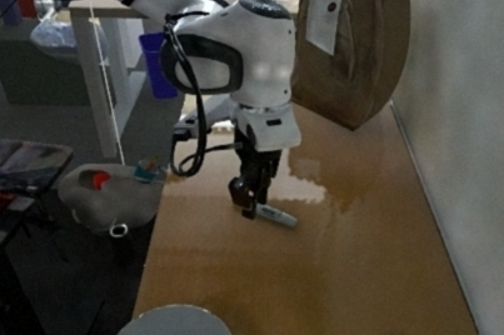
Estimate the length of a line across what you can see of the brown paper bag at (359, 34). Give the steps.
Physical span ~ 28.0 cm
Opposite edges: (296, 27), (408, 40)
Span in the image = sqrt((408 - 296)**2 + (40 - 27)**2) = 113 px
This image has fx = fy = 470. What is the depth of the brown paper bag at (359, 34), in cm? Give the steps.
Depth = focal length * physical span / span in the image = 470 * 28.0 / 113 = 116.5 cm
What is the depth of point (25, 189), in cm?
98.4
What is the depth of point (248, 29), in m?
0.59
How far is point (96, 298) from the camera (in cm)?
161.9
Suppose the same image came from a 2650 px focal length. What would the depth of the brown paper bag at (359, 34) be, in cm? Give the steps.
Depth = focal length * physical span / span in the image = 2650 * 28.0 / 113 = 656.6 cm
